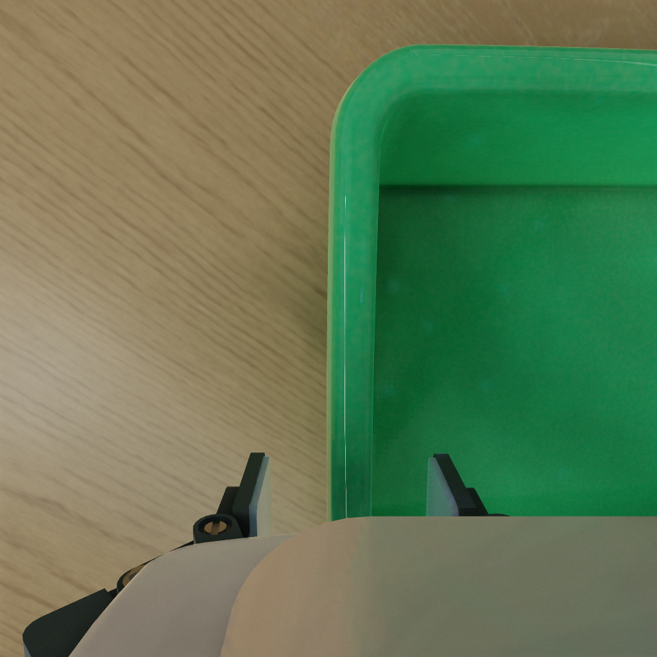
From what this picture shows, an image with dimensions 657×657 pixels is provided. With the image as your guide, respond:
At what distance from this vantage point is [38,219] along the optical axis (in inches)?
10.23

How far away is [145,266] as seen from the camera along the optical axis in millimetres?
271

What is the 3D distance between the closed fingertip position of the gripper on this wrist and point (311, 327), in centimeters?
11.0

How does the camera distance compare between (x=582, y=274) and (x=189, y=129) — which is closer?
(x=189, y=129)

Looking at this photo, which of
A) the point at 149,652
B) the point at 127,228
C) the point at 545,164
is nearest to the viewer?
the point at 149,652

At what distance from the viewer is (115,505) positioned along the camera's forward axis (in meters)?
0.291

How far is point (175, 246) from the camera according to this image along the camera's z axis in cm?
27.2

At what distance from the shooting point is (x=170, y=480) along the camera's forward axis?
0.294 meters

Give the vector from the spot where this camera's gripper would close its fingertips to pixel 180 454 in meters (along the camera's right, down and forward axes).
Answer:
(-0.089, 0.011, 0.093)

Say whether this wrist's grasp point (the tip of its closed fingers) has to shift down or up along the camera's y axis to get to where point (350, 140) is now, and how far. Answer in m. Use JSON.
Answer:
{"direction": "up", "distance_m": 0.111}

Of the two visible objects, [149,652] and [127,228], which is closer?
[149,652]

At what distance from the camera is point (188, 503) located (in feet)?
0.977

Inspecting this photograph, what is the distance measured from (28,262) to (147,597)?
21.4cm

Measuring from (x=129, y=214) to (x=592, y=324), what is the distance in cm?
26.2

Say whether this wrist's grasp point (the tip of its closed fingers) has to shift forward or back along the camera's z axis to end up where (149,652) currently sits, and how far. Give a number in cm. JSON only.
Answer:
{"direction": "back", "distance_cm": 11.4}

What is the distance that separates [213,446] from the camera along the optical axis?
0.965 ft

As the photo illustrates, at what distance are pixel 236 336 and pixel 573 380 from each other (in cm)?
19.8

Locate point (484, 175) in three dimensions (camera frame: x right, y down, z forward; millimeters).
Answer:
(76, -75, 263)

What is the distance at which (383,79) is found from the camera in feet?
0.493

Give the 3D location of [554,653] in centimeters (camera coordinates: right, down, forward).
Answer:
(1.3, 1.8, 3.0)

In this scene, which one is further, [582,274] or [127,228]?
[582,274]

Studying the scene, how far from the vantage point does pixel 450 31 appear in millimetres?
273

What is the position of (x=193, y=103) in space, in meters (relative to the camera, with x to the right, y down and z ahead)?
(-0.065, -0.109, 0.261)

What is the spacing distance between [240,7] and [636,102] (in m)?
0.183

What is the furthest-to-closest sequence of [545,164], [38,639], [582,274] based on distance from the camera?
[582,274] → [545,164] → [38,639]

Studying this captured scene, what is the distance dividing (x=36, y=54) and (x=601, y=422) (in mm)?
359

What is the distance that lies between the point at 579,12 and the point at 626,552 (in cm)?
32.2
